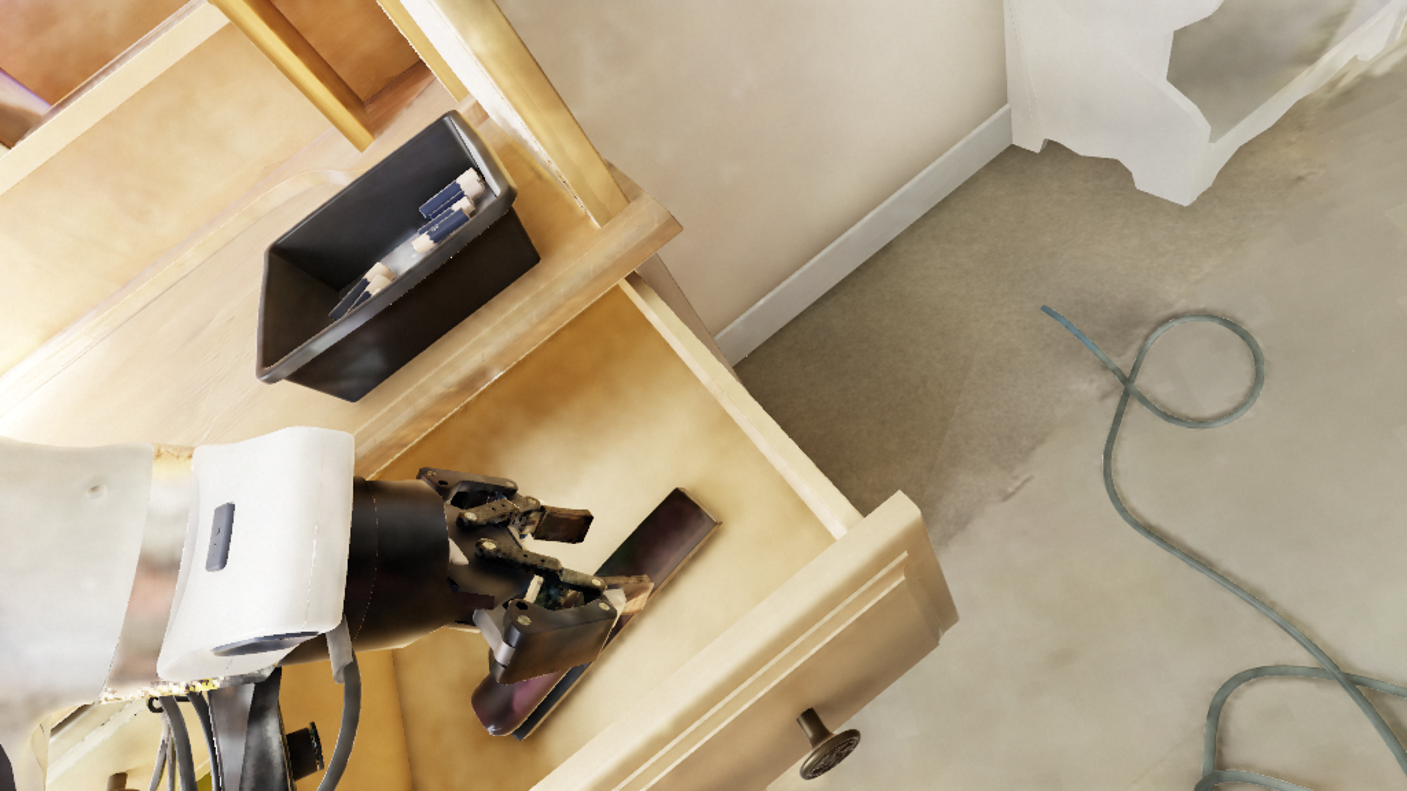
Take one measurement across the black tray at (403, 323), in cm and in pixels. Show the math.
Actual size ≈ 17.3 cm
Opposite edges: (255, 366), (508, 174)
Size in the image = √((508 − 255)² + (366 − 174)²) = 318 px
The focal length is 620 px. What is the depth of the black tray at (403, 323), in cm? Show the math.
Depth = focal length × actual size ÷ size in the image = 620 × 17.3 ÷ 318 = 33.7 cm
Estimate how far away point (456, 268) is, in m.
0.345
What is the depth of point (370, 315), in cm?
32.9
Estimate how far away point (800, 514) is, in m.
0.389
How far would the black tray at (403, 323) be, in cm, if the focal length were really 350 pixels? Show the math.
Depth = focal length × actual size ÷ size in the image = 350 × 17.3 ÷ 318 = 19.0 cm
